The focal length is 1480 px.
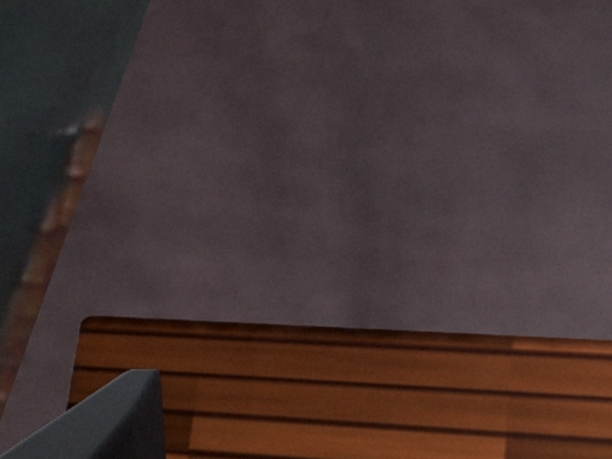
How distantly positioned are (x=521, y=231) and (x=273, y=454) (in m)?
0.515

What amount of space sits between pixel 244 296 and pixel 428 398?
0.548 metres

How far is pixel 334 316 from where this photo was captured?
43.38 inches

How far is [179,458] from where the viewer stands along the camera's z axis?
61.1 centimetres

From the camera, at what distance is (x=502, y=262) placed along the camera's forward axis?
1.076m

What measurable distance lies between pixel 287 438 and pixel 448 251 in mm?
507

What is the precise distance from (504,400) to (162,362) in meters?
0.145

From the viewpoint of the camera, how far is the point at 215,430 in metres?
0.610

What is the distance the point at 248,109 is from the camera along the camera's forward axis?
46.14 inches

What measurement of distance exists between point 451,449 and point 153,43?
0.703 meters

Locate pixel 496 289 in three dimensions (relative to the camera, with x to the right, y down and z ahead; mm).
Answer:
(137, 43, 1071)

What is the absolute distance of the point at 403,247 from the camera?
110.1 centimetres

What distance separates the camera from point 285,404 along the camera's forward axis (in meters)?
0.604

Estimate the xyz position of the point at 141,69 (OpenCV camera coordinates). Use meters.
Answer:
(-0.134, -0.131, 1.211)

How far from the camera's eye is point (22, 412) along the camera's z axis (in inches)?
45.44

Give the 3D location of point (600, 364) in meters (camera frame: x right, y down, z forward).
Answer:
(0.113, 0.052, 0.572)

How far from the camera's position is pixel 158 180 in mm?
1177
